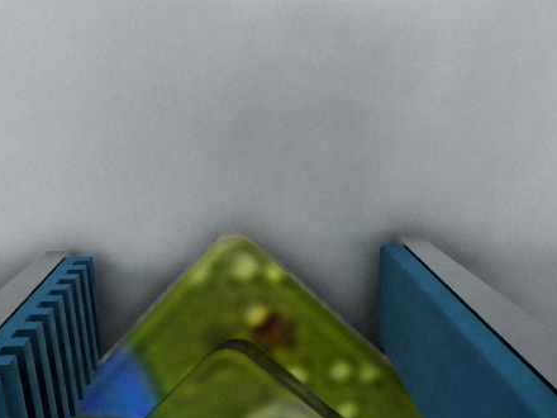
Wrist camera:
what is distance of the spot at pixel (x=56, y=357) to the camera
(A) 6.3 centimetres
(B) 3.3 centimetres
(A) 6.3 centimetres
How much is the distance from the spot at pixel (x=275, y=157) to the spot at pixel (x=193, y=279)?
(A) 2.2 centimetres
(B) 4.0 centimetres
(A) 2.2 centimetres
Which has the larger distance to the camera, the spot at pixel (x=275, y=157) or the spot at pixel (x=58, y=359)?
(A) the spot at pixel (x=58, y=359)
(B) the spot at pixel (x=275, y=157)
(B) the spot at pixel (x=275, y=157)
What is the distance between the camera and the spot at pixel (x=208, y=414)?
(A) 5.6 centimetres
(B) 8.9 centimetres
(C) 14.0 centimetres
(B) 8.9 centimetres
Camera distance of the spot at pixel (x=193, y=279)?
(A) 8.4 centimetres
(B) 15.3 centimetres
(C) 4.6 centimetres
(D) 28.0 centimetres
(A) 8.4 centimetres
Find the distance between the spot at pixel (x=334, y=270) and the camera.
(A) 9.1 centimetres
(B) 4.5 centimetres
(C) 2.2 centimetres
(A) 9.1 centimetres
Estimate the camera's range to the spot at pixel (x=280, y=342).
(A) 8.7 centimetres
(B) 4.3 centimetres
(A) 8.7 centimetres
